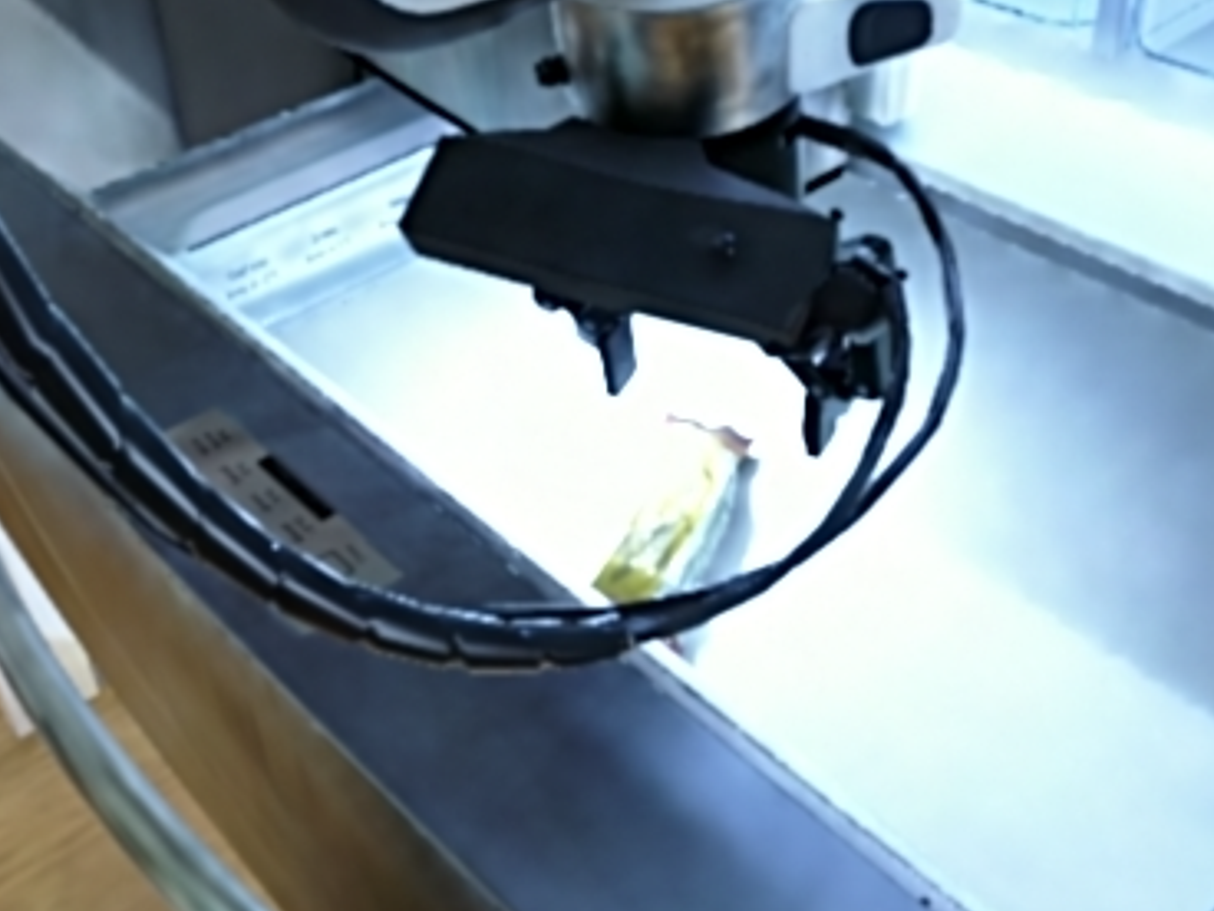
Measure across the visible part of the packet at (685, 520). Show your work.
Physical size ≈ 4.5 cm
Endpoints: (640, 500), (718, 535)
Apparent size = √((718 - 640)² + (535 - 500)²) = 85 px
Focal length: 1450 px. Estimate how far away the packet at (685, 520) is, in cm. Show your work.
Distance = focal length · physical size / apparent size = 1450 · 4.5 / 85 = 76.8 cm
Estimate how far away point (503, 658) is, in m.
0.314
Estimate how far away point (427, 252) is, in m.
0.480
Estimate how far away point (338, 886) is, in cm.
59.2
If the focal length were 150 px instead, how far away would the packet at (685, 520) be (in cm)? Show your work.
Distance = focal length · physical size / apparent size = 150 · 4.5 / 85 = 7.9 cm
